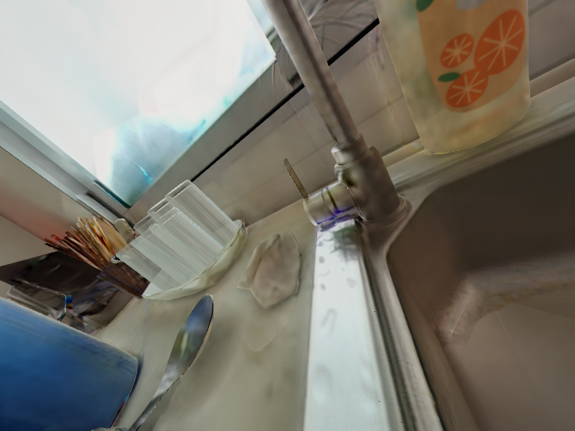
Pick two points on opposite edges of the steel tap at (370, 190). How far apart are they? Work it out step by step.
Actual size ~ 9.4 cm
Endpoints: (347, 142), (388, 225)
Size in pixels = sqrt((388 - 347)**2 + (225 - 142)**2) = 93 px
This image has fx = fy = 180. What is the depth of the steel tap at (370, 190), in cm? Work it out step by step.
Depth = focal length * actual size / size in pixels = 180 * 9.4 / 93 = 18.2 cm
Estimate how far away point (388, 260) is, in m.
0.166
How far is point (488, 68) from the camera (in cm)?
15.6
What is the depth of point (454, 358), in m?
0.206
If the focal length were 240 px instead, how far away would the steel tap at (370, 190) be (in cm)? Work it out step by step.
Depth = focal length * actual size / size in pixels = 240 * 9.4 / 93 = 24.3 cm
